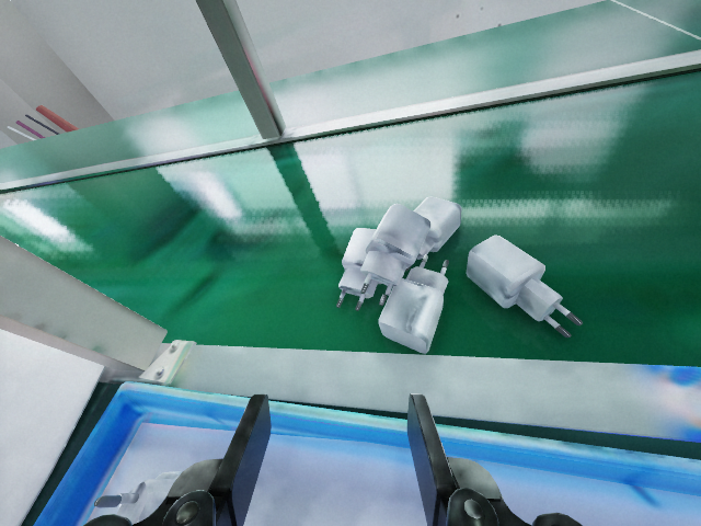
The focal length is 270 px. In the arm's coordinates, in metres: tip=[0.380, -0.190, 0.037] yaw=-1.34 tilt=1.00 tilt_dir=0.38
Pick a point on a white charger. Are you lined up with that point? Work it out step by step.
White charger: pixel (408, 232)
Going straight down, the gripper lands at: (363, 422)
Gap right in the image ≈ 0.045 m
Gap up in the image ≈ 0.129 m
Image right, in the arm's axes = (cos(yaw), sin(yaw)) = (cos(-1.34), sin(-1.34)) = (0.229, -0.973)
Image up, in the arm's axes = (-sin(yaw), cos(yaw)) = (0.973, 0.229)
Move = gap right * image right + gap up * image up = 0.045 * (0.229, -0.973) + 0.129 * (0.973, 0.229) = (0.136, -0.014) m
Goal = tip + move = (0.380, -0.190) + (0.136, -0.014) = (0.516, -0.204) m
Length of the move = sqrt(0.136^2 + (-0.014)^2) = 0.137 m
Lined up (within 0.02 m)? 0.137 >= 0.02, so no
